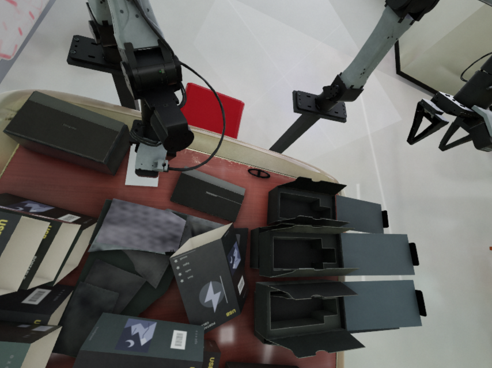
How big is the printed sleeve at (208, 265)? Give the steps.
Physical span ≈ 18.8 cm
Edges: (199, 235), (226, 321)
Span in the image = sqrt((226 - 199)^2 + (321 - 235)^2) = 90 px
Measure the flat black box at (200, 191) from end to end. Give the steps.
Physical span ≈ 16.7 cm
Edges: (176, 183), (240, 206)
Span in the image = sqrt((240 - 176)^2 + (206 - 183)^2) = 68 px
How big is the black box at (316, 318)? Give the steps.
Physical span ≈ 37.7 cm
Edges: (255, 321), (426, 313)
Span in the image = sqrt((426 - 255)^2 + (321 - 313)^2) = 171 px
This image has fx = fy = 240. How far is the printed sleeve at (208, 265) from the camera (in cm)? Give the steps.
Depth = focal length * physical span / span in the image = 240 * 18.8 / 90 = 50.1 cm
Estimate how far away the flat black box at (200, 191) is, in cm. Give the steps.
Depth = focal length * physical span / span in the image = 240 * 16.7 / 68 = 58.9 cm
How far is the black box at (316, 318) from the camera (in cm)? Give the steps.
Depth = focal length * physical span / span in the image = 240 * 37.7 / 171 = 52.9 cm
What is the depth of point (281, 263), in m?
0.56
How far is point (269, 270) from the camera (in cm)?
48.2
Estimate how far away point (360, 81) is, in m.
0.67
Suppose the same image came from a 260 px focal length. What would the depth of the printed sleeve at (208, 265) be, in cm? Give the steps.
Depth = focal length * physical span / span in the image = 260 * 18.8 / 90 = 54.3 cm
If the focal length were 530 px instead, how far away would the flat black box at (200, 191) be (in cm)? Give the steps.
Depth = focal length * physical span / span in the image = 530 * 16.7 / 68 = 130.2 cm
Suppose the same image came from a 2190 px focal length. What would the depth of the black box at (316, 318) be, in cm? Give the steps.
Depth = focal length * physical span / span in the image = 2190 * 37.7 / 171 = 482.8 cm
